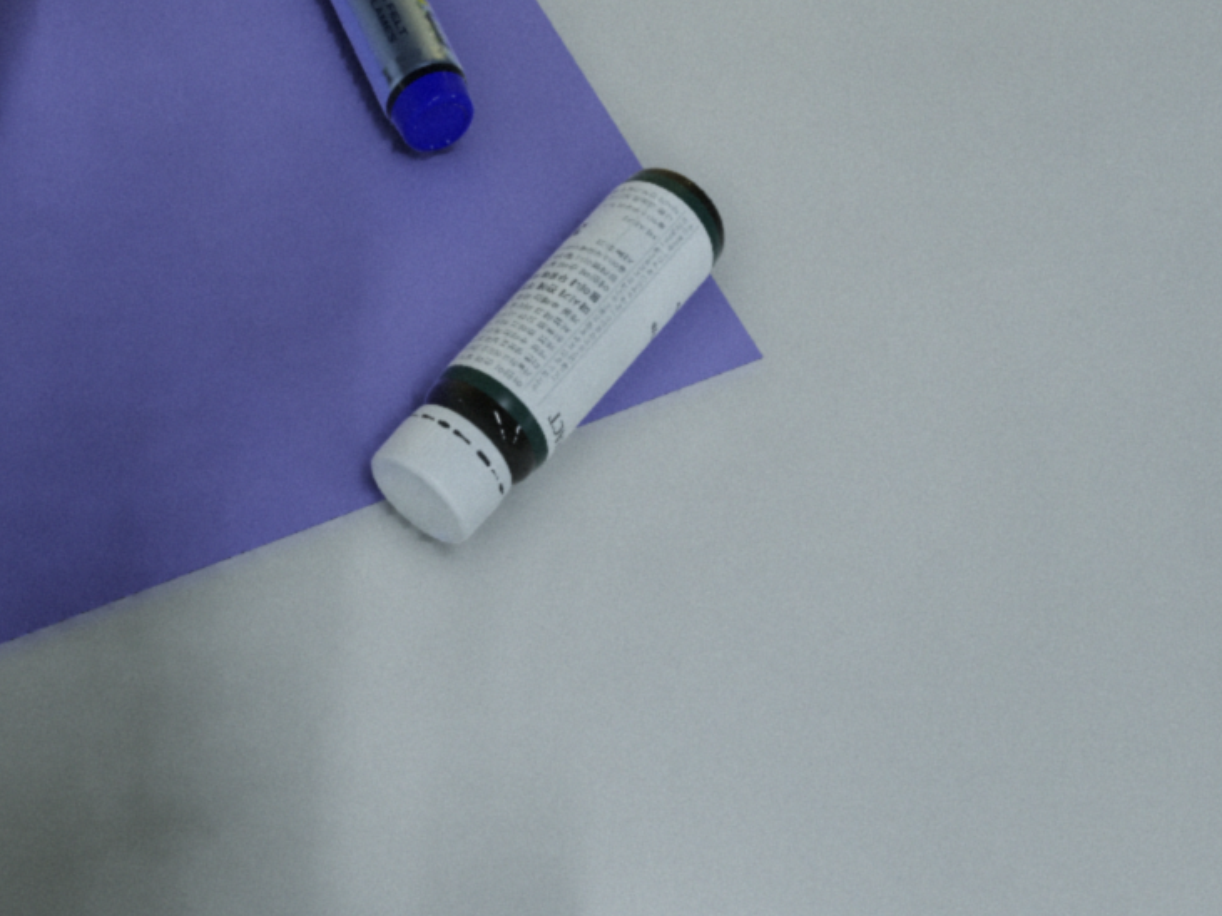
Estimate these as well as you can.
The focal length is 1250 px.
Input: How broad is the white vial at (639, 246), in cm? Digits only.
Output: 2.3
